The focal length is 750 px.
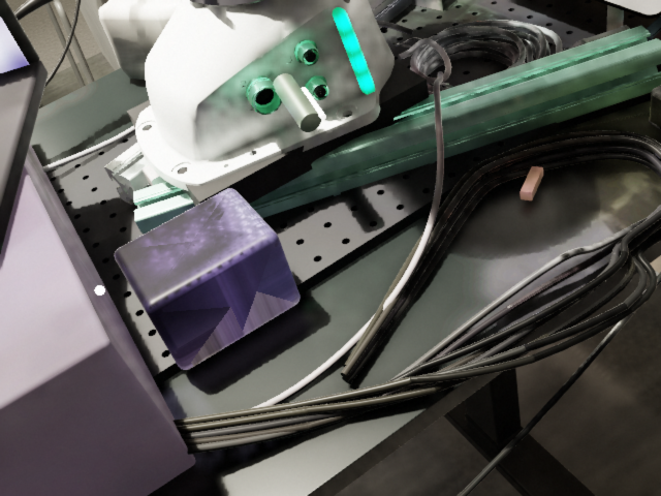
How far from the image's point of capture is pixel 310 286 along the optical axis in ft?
1.777

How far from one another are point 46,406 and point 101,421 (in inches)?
1.28

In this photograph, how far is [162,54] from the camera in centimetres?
56.3

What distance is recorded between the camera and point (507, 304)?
0.492 m

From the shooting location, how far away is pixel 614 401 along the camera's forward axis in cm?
125.0

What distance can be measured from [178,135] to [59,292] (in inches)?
7.89

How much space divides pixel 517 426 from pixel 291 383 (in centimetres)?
73.2

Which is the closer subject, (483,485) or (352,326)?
(352,326)

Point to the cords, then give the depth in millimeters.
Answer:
(349, 369), 466 millimeters

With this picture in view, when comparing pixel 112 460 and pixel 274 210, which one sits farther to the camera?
pixel 274 210

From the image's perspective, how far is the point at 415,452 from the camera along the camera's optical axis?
127.0 cm

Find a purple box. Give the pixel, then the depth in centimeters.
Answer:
[239,285], 48.0 centimeters

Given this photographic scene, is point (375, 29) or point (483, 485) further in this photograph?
point (483, 485)

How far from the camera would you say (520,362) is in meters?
0.441

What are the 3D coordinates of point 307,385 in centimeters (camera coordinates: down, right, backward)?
(8.8, -1.5, -47.9)

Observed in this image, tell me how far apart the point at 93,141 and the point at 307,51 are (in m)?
0.324

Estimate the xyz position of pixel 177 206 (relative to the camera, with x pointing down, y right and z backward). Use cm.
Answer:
(-3.2, -11.7, -57.2)

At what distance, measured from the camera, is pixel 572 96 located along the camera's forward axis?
0.600m

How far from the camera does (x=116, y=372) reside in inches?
14.74

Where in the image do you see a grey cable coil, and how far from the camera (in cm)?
(463,33), 69.8 cm
